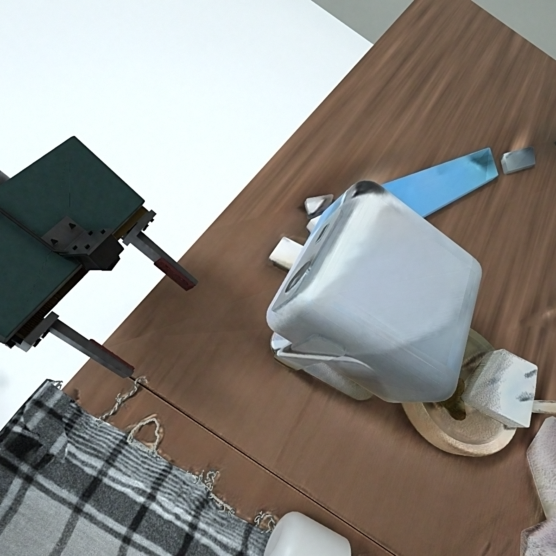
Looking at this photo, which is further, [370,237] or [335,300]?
[370,237]

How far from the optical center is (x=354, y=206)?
1.174 ft

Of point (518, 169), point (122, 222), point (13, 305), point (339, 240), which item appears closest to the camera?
point (13, 305)

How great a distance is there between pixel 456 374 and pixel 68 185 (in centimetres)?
37.0

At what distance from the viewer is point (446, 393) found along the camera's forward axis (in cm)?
33.6

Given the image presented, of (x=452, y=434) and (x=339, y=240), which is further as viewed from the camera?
(x=452, y=434)

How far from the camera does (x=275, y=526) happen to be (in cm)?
39.3

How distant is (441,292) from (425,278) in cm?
2.2

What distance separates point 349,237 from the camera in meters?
0.340

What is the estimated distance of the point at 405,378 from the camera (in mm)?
333

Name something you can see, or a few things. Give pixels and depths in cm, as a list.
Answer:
- white block (504, 377): 48.6 cm
- rounded blue-grey box (344, 296): 31.8 cm
- flat blue block (432, 184): 64.9 cm

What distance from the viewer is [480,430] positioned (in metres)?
0.486

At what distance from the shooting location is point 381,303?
332mm

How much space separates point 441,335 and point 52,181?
0.355 metres

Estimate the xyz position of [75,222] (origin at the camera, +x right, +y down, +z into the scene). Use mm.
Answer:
(-153, -42, 279)

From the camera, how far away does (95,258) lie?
25.4cm

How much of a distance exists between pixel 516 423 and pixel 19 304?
0.553 meters

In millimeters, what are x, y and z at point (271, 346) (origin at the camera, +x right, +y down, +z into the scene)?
(-8, 86, 465)
